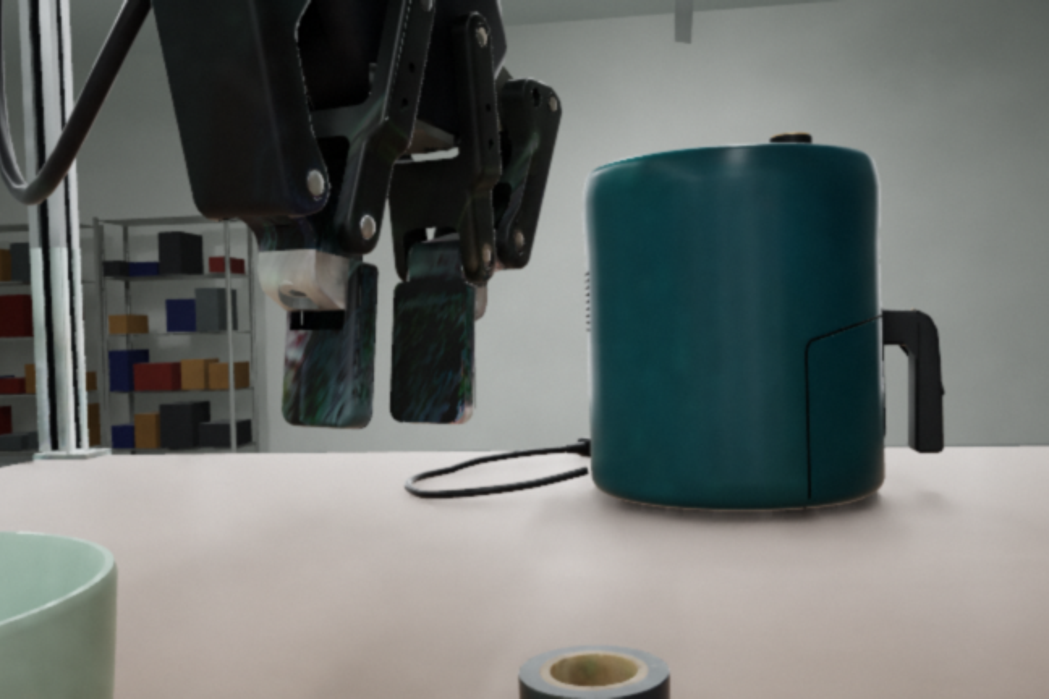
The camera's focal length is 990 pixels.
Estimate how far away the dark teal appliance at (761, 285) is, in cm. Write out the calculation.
Actual size ~ 25.1 cm
Edges: (757, 144), (770, 511)
Size in the image = sqrt((770 - 757)**2 + (511 - 144)**2) = 367 px
Depth = focal length * actual size / size in the image = 990 * 25.1 / 367 = 67.7 cm
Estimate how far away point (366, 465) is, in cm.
102.9
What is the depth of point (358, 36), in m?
0.220
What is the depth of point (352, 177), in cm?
21.6
